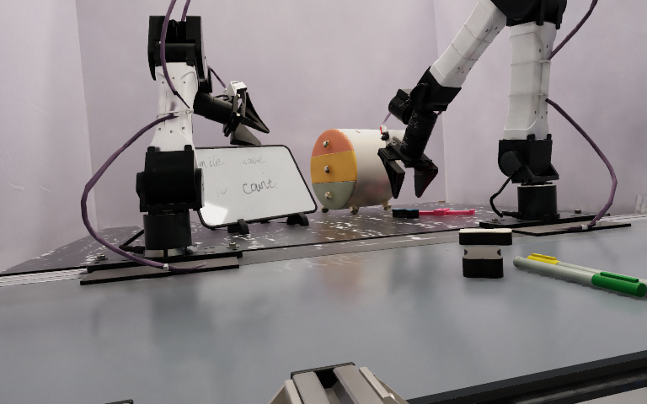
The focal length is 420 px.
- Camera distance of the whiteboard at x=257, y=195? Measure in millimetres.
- 969 millimetres
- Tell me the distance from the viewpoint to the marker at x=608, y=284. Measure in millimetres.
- 340 millimetres
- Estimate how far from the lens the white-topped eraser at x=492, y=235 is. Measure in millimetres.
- 584 millimetres
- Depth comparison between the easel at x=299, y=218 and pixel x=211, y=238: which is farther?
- the easel at x=299, y=218
